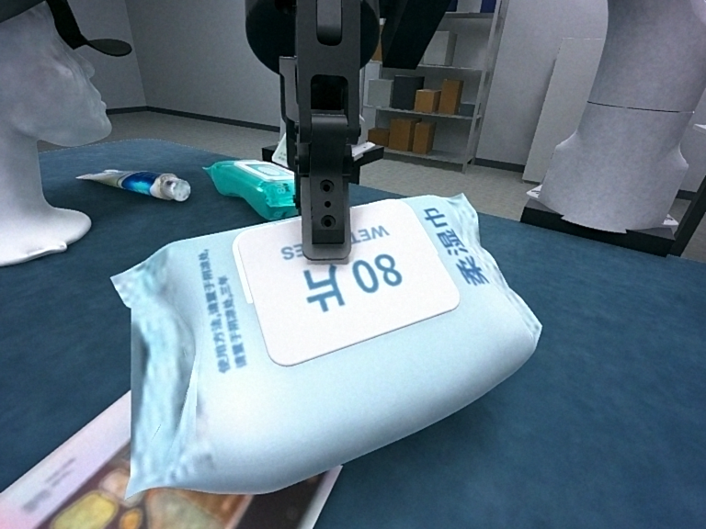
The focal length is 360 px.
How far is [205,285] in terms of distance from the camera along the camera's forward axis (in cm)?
15.7

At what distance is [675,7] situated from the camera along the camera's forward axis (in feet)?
1.19

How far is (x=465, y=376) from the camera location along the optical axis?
154mm

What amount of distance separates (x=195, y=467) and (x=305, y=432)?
0.129 ft

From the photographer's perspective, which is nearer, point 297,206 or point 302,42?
point 302,42

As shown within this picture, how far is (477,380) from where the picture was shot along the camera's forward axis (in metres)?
0.16

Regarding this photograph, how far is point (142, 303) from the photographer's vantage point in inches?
6.57

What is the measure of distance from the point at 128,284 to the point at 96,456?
3.85 inches

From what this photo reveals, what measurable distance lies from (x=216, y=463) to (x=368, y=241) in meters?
0.11

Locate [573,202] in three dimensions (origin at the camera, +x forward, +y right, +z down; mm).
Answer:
(475, 288, -81)

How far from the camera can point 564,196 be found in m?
0.48

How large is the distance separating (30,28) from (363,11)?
0.32 m

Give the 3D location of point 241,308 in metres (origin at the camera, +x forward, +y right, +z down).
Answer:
(0.153, -0.047, 0.018)

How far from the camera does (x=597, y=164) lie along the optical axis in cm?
44.9

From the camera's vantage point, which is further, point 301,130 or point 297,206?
point 297,206

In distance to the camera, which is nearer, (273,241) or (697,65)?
(273,241)

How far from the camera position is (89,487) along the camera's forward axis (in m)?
0.18
